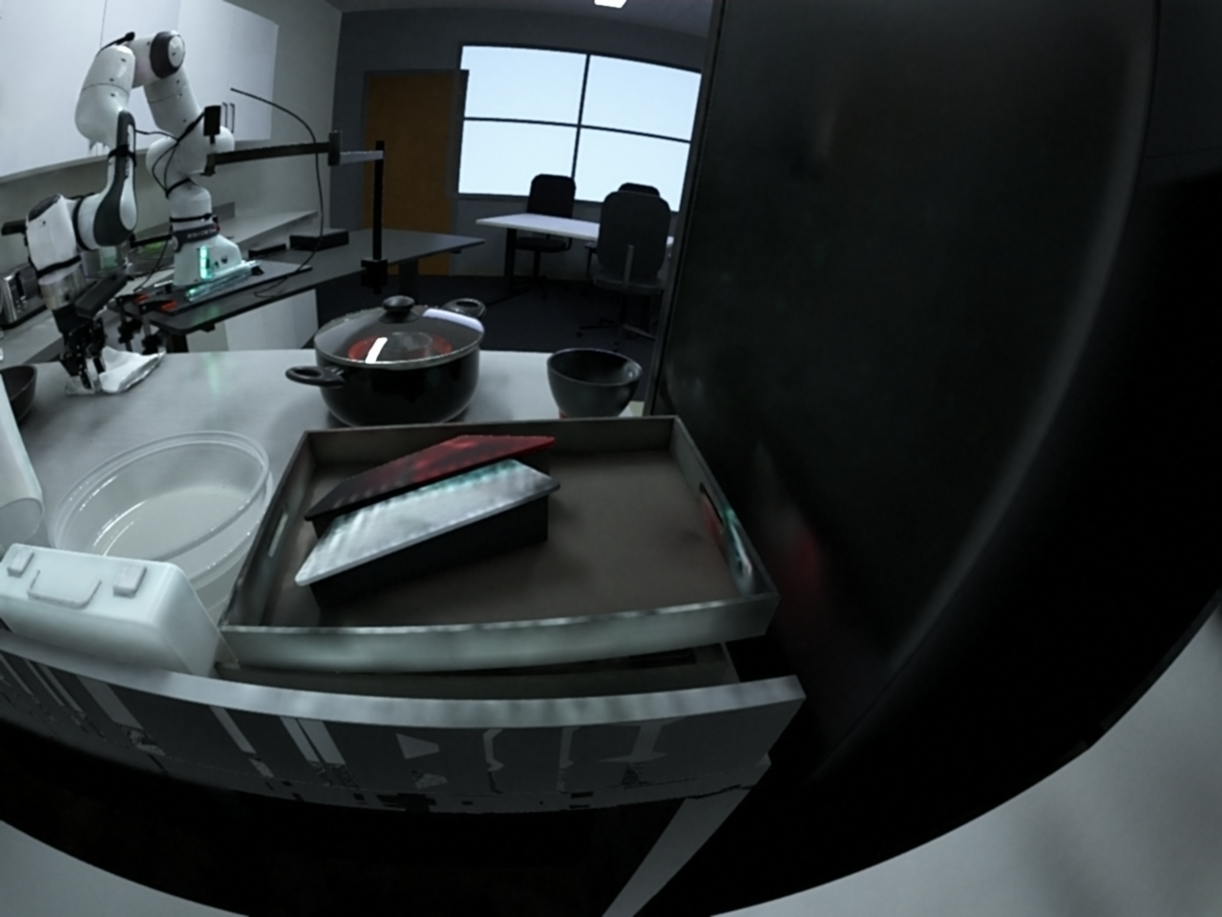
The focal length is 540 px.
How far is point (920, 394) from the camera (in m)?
0.321
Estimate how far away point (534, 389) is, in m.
0.854
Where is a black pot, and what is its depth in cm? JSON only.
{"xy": [452, 386], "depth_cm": 68.4}
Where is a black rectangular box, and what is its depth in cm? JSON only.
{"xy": [490, 529], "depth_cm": 41.8}
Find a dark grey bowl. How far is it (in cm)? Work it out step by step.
Pixel: (597, 376)
Opposite edges: (549, 383), (638, 383)
Span in the image = 638 - 549 = 89 px
True span ≈ 11.8 cm
Depth = focal length × true span / span in the image = 540 × 11.8 / 89 = 71.6 cm
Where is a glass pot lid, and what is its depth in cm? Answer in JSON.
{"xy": [437, 332], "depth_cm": 67.6}
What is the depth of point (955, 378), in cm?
28.9
